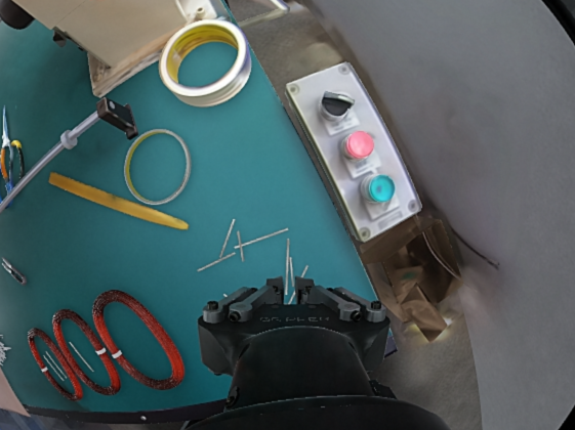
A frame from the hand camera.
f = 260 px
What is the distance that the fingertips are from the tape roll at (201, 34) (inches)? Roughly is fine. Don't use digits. Eleven inches.
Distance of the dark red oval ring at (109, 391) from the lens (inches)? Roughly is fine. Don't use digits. Nine inches.
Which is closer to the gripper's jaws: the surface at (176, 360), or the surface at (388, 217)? The surface at (388, 217).
